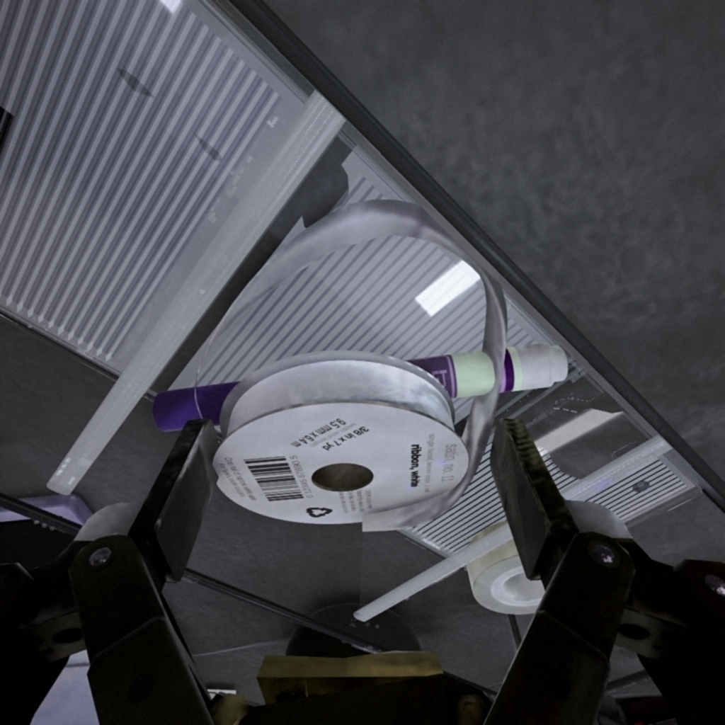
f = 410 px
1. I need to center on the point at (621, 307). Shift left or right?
right
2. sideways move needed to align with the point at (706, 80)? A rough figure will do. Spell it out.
nine centimetres right
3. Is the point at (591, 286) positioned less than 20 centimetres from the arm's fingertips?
yes
